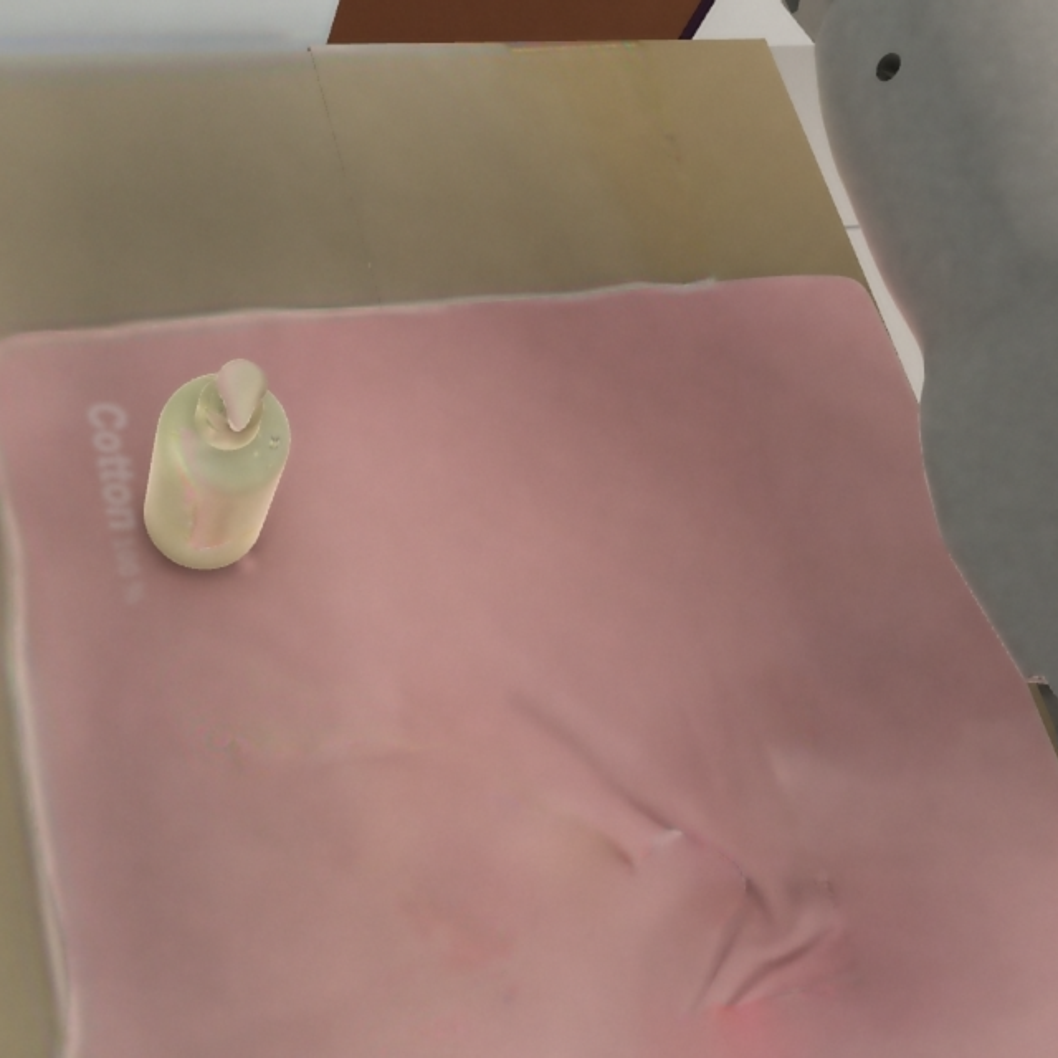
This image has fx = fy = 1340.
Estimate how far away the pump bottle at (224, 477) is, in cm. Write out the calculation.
True span ≈ 7.0 cm
Opposite edges: (152, 454), (274, 493)
Apparent span = √((274 - 152)² + (493 - 454)²) = 128 px
Distance = focal length · true span / apparent span = 1340 · 7.0 / 128 = 73.3 cm
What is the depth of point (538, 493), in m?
0.892
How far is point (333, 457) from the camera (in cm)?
86.4
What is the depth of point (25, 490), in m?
0.803
